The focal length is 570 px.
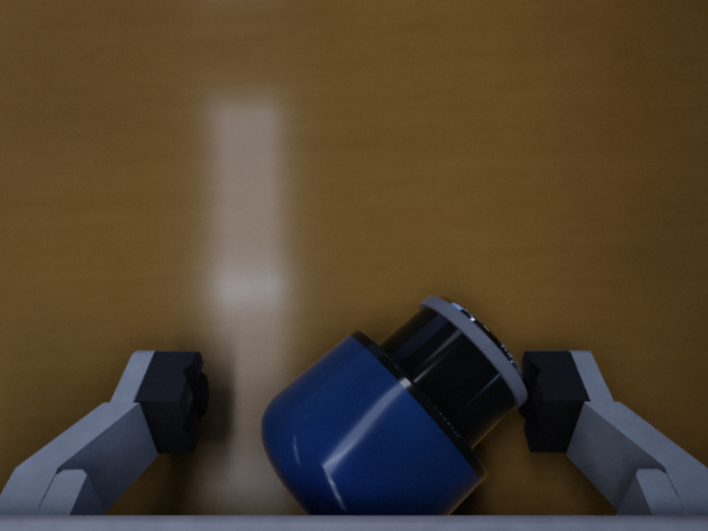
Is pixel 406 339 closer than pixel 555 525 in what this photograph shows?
No

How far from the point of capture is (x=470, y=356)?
115mm

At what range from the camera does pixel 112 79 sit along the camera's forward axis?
171 mm

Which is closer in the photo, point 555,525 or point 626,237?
point 555,525

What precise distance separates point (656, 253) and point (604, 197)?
21 millimetres

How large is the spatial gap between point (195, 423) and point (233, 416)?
18 mm

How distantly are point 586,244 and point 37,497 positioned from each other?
0.460ft

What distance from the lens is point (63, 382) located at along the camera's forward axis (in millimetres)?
151

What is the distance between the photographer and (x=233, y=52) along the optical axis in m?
0.173

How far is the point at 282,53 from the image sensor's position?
0.172 metres

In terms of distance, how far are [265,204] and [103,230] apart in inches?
1.78

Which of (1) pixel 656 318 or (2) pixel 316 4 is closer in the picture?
(1) pixel 656 318

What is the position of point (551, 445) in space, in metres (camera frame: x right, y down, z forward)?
(0.044, 0.040, 0.127)

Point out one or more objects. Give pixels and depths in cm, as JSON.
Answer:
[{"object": "blue bottle cap", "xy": [365, 418], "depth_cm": 10.6}]

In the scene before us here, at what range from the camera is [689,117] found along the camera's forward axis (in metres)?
0.165

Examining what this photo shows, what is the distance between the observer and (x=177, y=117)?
0.168 m

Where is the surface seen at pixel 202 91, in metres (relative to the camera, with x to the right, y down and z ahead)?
(-0.044, -0.051, 0.170)

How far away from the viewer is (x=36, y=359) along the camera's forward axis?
0.153 metres
